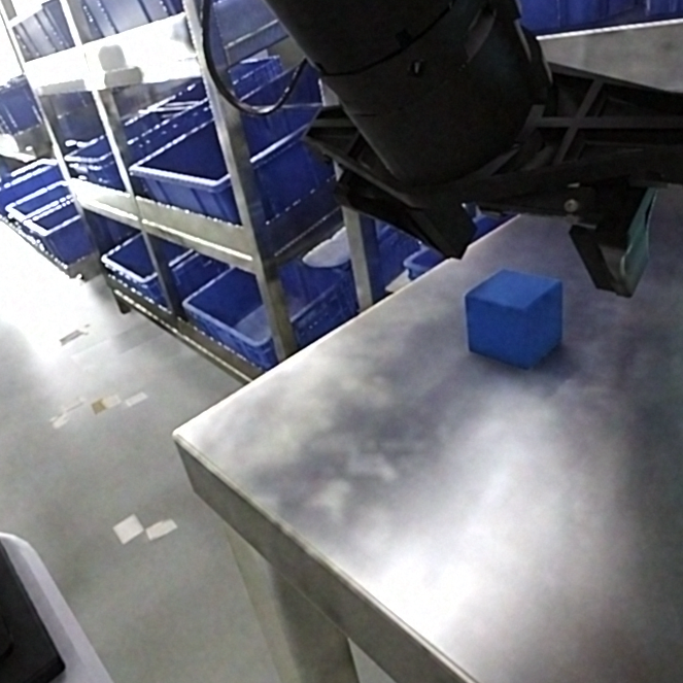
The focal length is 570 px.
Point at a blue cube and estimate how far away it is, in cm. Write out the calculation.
Location: (519, 327)
Edge pixels: (465, 319), (562, 319)
Size in pixels = 562 - 465 = 97 px
Physical size ≈ 4.7 cm
Depth = focal length × physical size / size in pixels = 570 × 4.7 / 97 = 27.6 cm
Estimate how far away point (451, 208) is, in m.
0.274
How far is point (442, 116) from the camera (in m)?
0.171
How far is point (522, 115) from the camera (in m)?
0.184
